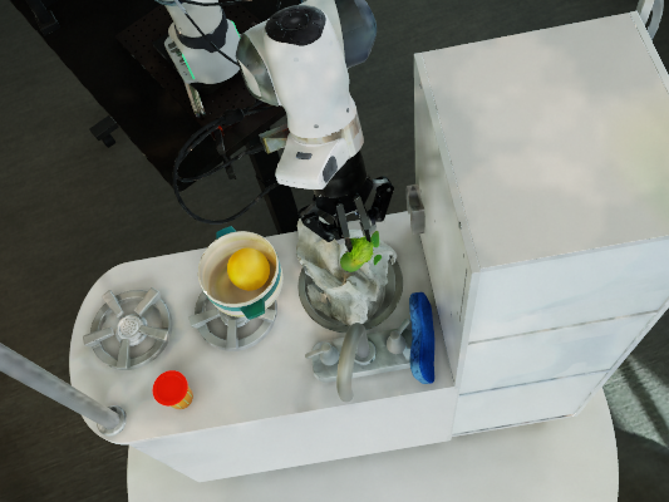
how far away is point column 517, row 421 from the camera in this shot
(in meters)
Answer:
About 1.302 m.
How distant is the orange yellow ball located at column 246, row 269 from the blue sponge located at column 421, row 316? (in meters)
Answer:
About 0.265 m.
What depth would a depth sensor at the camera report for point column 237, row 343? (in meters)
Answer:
About 1.038 m.
